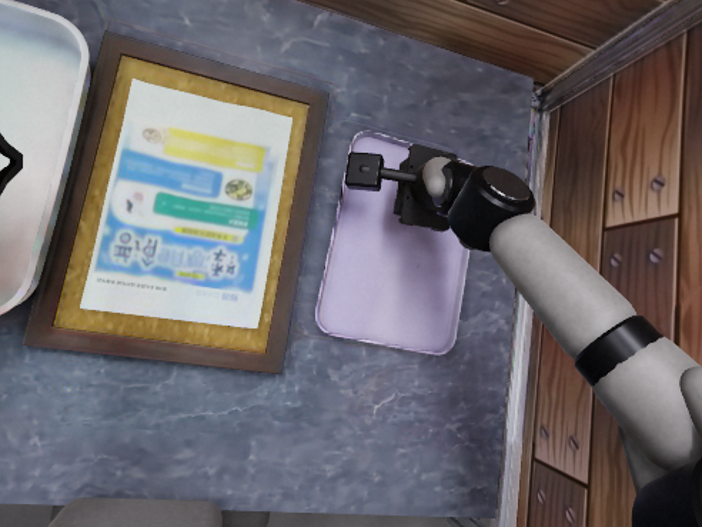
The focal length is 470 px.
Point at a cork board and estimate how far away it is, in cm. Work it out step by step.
Location: (226, 82)
Opposite edges: (151, 359), (229, 64)
Size in pixels = √((229 - 151)² + (359 - 64)²) = 305 px
Physical size ≈ 40.2 cm
Depth = focal length · physical size / size in pixels = 470 · 40.2 / 305 = 61.9 cm
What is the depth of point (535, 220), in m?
0.40
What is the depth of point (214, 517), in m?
0.52
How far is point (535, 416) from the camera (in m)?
0.77
